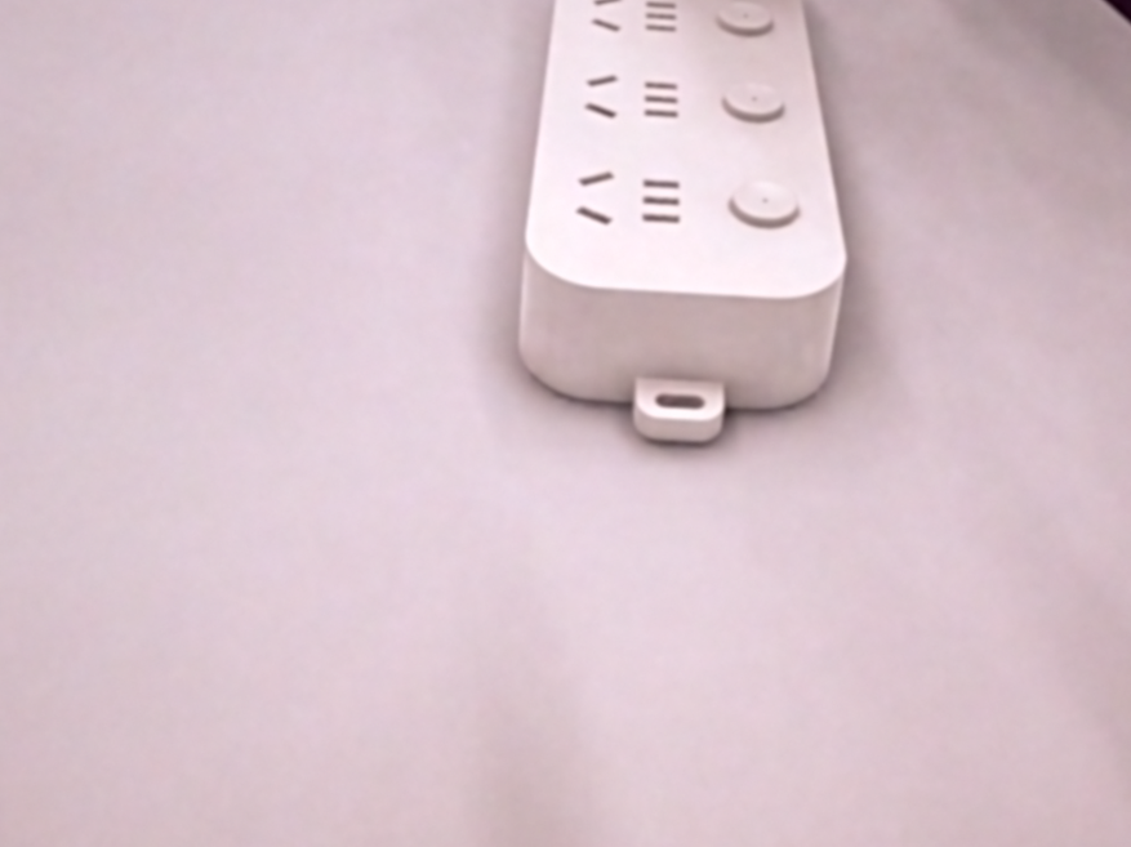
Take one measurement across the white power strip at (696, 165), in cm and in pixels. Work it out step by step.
Actual size ≈ 6.7 cm
Edge pixels: (536, 145), (832, 182)
Size in the image = √((832 − 536)² + (182 − 145)²) = 298 px
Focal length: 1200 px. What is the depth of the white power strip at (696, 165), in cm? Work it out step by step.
Depth = focal length × actual size / size in the image = 1200 × 6.7 / 298 = 27.0 cm
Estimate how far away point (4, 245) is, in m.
0.280
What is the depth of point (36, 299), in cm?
26.8
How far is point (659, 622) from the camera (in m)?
0.219
